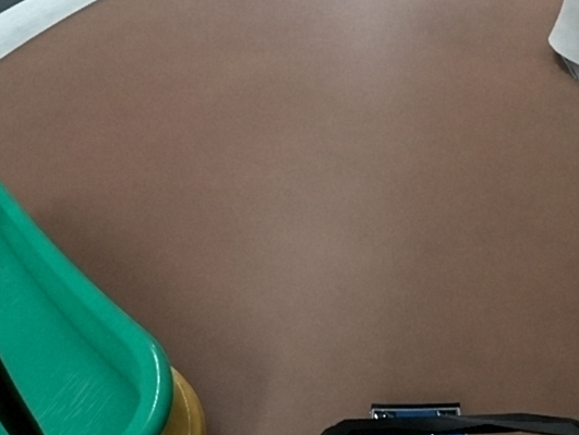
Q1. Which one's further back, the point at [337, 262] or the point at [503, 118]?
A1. the point at [503, 118]

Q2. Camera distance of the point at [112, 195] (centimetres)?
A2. 32.5cm

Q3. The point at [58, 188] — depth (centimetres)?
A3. 34.4cm

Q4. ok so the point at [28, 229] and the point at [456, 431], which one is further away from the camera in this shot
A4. the point at [28, 229]

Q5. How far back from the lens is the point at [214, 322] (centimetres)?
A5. 23.2cm

